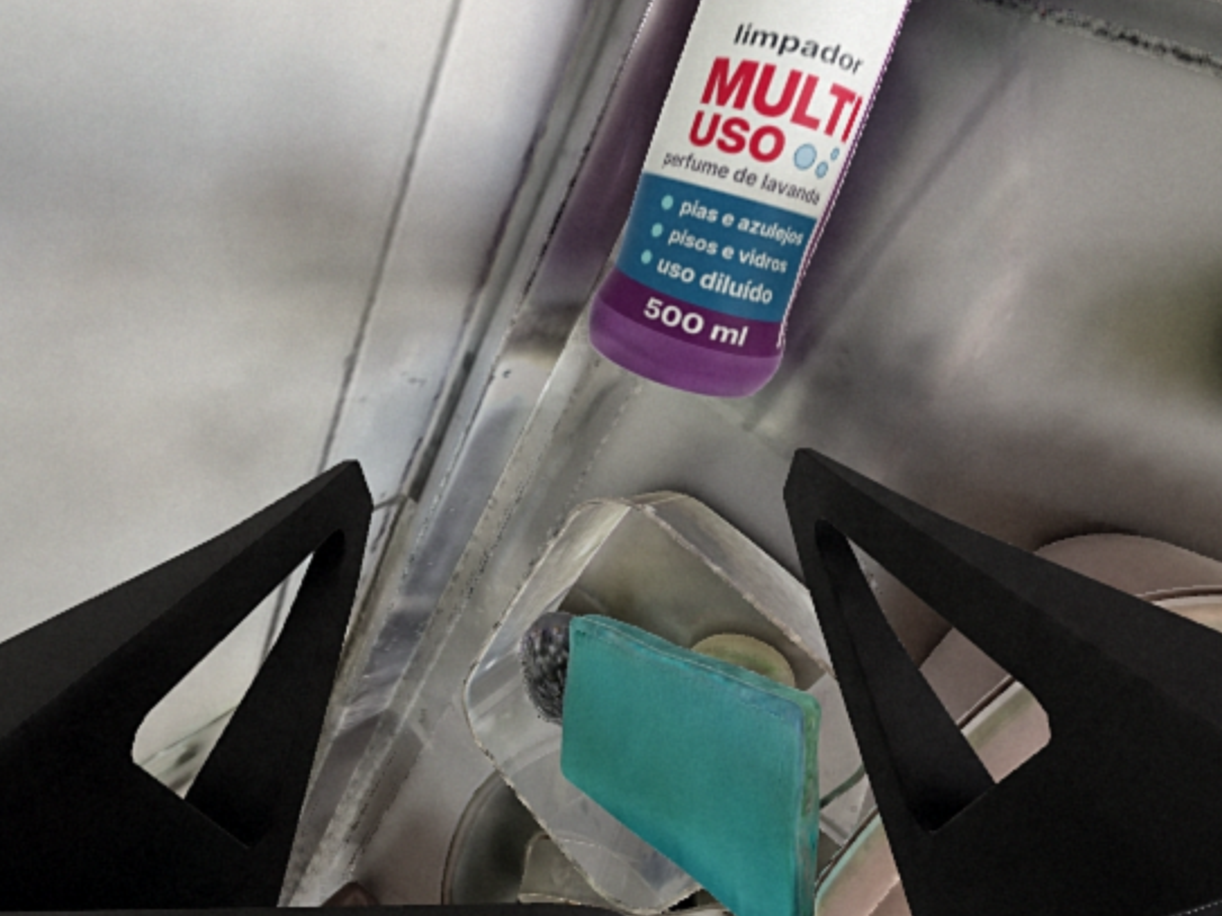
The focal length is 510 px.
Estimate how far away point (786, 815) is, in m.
0.157
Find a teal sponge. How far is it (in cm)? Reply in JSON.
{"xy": [656, 701], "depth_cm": 19.9}
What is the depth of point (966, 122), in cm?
16.3
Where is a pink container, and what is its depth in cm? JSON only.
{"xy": [1157, 561], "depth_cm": 12.8}
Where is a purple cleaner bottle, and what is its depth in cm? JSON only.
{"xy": [741, 181], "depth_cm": 13.7}
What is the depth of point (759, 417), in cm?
21.5
